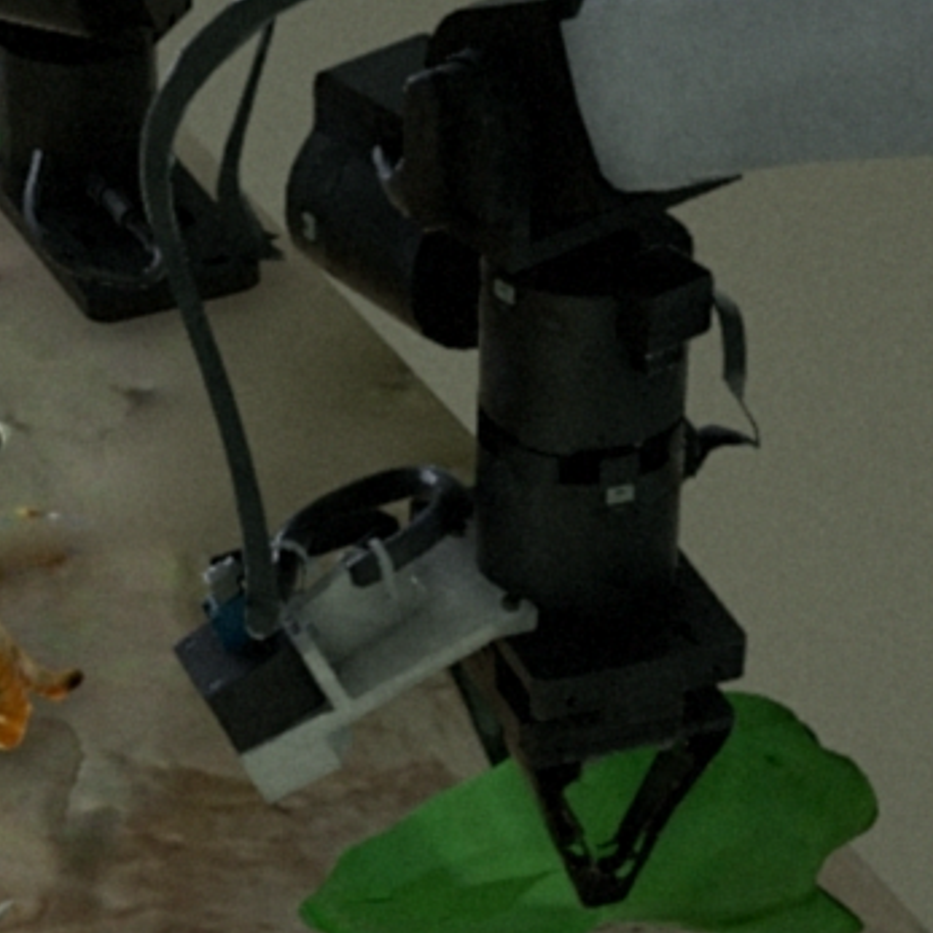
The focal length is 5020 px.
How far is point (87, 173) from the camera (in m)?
1.88
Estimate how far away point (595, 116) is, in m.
1.27
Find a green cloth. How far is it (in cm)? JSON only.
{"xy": [743, 826], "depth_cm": 143.9}
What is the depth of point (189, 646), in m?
1.39
